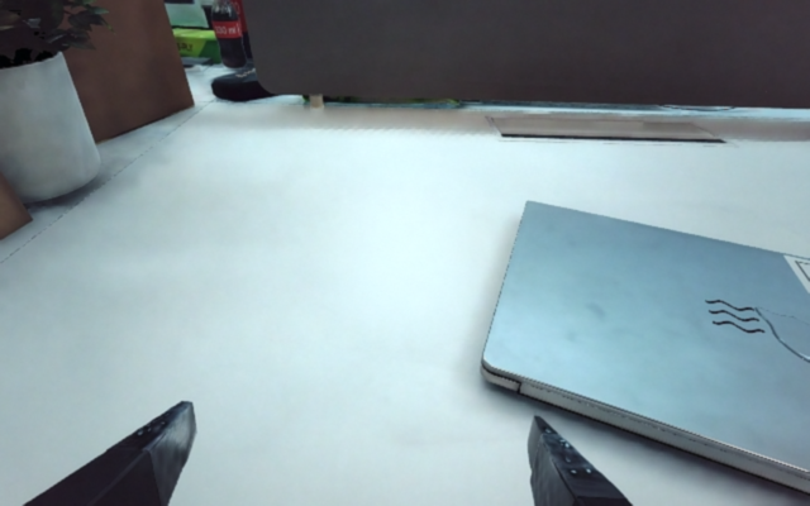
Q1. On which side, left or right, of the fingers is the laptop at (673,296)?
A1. right

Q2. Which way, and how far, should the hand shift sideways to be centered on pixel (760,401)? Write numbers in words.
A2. right twenty-two centimetres

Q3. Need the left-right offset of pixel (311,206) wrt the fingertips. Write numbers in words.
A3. left nine centimetres

